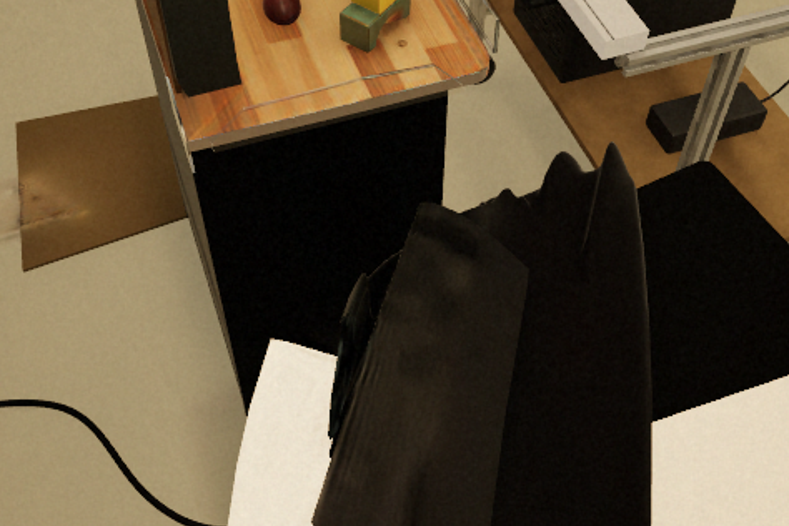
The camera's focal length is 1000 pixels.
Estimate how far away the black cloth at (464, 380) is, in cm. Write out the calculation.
Physical size ≈ 21.3 cm
Edges: (333, 380), (650, 380)
Size in pixels = 650 − 333 = 317 px
Distance from the camera = focal length × physical size / size in pixels = 1000 × 21.3 / 317 = 67.2 cm
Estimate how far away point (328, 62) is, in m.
0.813
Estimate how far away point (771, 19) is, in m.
0.881
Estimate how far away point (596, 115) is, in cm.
130.1
